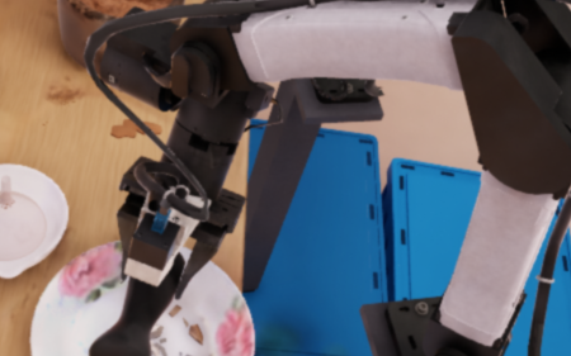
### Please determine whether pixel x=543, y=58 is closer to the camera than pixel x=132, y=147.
Yes.

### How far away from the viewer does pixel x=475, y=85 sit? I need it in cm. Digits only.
61.1

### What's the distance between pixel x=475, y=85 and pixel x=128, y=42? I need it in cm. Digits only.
30.8

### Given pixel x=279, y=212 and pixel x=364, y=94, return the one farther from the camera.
pixel x=279, y=212

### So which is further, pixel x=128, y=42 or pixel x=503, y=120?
pixel x=128, y=42

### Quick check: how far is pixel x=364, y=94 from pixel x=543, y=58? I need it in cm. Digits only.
48.4

